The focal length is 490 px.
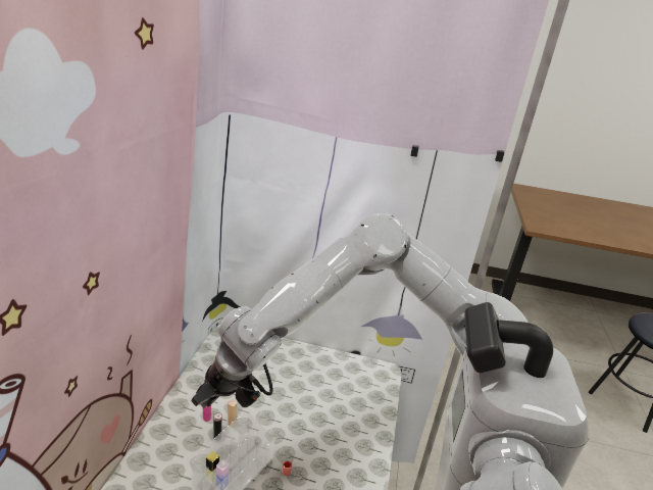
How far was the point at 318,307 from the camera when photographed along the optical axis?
0.91 metres

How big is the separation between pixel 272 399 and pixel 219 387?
40.1cm

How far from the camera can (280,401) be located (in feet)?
4.31

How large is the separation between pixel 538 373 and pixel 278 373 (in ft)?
2.73

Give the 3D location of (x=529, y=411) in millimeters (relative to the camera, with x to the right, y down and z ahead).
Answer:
(285, 235, 687)

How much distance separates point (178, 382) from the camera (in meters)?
1.33

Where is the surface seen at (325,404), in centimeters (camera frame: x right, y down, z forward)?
(-0.1, 43.3, 132.2)

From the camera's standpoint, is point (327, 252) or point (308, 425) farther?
point (308, 425)

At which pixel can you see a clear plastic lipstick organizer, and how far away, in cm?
[241, 435], 114.8 cm

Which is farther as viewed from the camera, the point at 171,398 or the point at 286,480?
the point at 171,398

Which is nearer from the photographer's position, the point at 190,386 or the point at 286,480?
the point at 286,480

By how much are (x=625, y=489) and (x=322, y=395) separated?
158.6 centimetres

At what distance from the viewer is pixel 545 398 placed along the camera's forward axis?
70.4 cm

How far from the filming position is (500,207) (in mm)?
1266

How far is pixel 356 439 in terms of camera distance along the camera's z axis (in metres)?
1.23

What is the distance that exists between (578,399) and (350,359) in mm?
835

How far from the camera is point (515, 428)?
26.94 inches

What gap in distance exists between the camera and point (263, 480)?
110.5 centimetres
